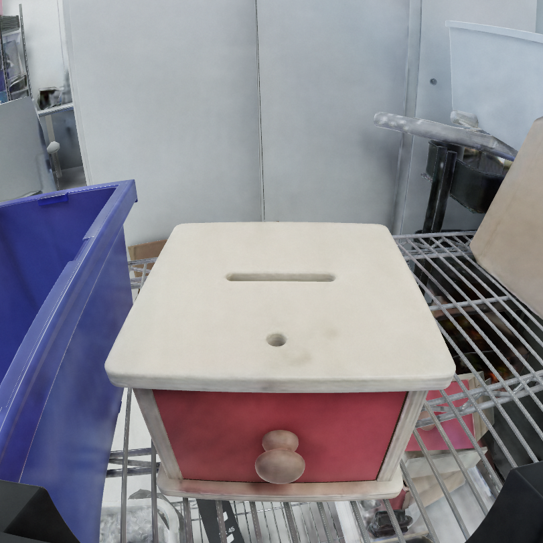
Operator: Compare the depth of pixel column 91, row 329 and pixel column 441, row 351; which is closer to the camera?
Robot: Pixel column 441, row 351 is nearer the lens.
Operator: Does the camera see the wooden box at pixel column 334, row 365 at a greater distance than pixel column 270, row 266? Answer yes or no.
Robot: No
Operator: Which one is more distant from the lens: pixel column 408, row 424 or pixel column 233, row 474?
Robot: Pixel column 233, row 474 is deeper.
Operator: Please compute the straight-line distance between the wooden box at pixel column 334, row 365 and pixel column 441, row 351. (Unit: millimeters)
Robot: I'd say 50 mm.
Operator: Please report the distance between the lens and pixel column 14, row 475. (Unit: millimeters)
Robot: The camera is 91 mm from pixel column 14, row 475.
Operator: What's the camera depth reading for pixel column 515, row 275, in millimeters?
Robot: 395 mm or so.
